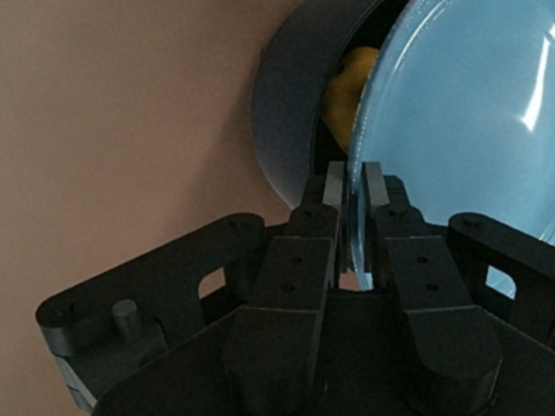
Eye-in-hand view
How far off is point 69,148 from whoever took this picture?
Options: 10.8 cm | 22.5 cm
22.5 cm
What's the distance from my viewpoint to point 109,50?
Options: 21.4 cm | 10.7 cm
21.4 cm
Which object has the greater depth, point 194,392 or point 431,41?
Options: point 431,41 | point 194,392
point 431,41
Please tell me the depth of point 108,355 as seen from the camera.
Options: 1.7 cm | 3.7 cm | 8.1 cm | 0.8 cm
8.1 cm
Give an estimate of the distance between point 194,392 and point 431,41.
Options: 29.2 cm | 14.5 cm | 7.2 cm
14.5 cm
I wonder if point 139,26 is further away from the camera than point 460,28.
Options: Yes | No
Yes
What's the 3D distance point 108,355 to point 139,26?
Options: 18.4 cm | 10.6 cm
18.4 cm
